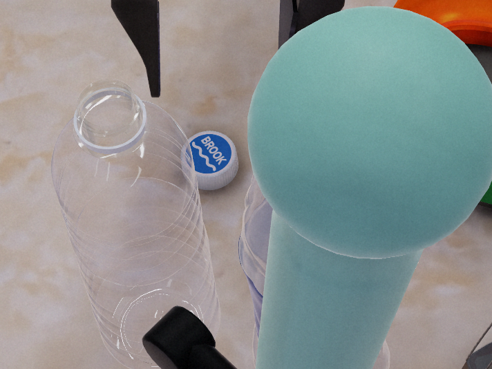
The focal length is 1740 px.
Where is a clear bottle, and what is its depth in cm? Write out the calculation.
Pixel: (128, 261)
Edges: (71, 244), (200, 206)
Span in pixels = √((200 − 71)² + (244 − 206)²) = 134 px
Physical span ≈ 6.1 cm
Depth = focal length × physical span ÷ span in pixels = 1740 × 6.1 ÷ 134 = 79.2 cm
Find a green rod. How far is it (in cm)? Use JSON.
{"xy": [343, 155], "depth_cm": 30.7}
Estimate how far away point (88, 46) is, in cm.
98.5
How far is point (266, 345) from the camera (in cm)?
41.9
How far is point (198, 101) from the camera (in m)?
0.96
